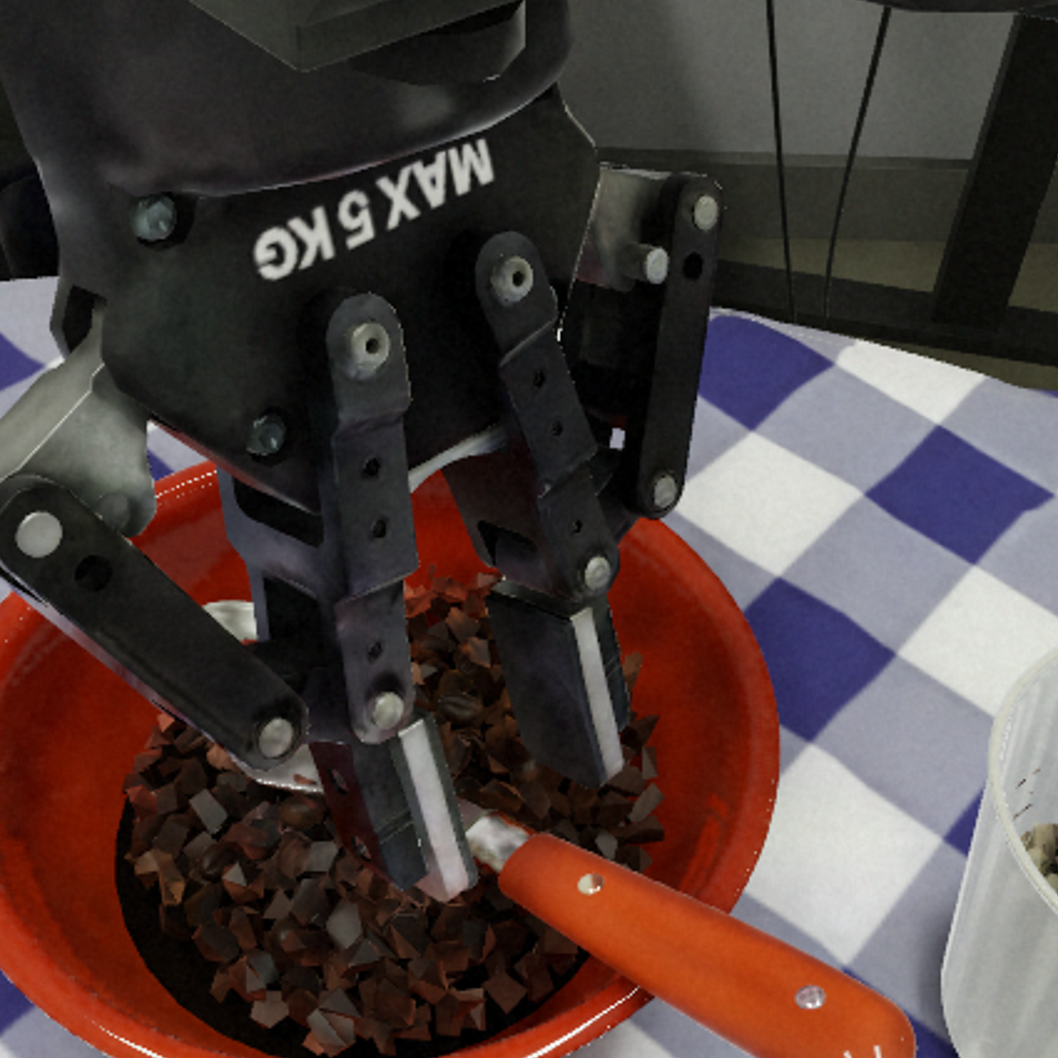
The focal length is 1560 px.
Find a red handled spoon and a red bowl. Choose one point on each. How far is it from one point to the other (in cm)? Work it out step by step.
Red handled spoon: at (665, 929), depth ≈ 27.5 cm
Red bowl: at (33, 904), depth ≈ 29.1 cm
Offset across the image ≈ 11.9 cm
Depth offset = 29.1 − 27.5 = 1.6 cm
Total distance = √(offset across the image² + depth offset²) = √(11.9² + 1.6²) = 12.0 cm
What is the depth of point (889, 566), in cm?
44.0
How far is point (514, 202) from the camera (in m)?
0.23
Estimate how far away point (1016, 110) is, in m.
1.42
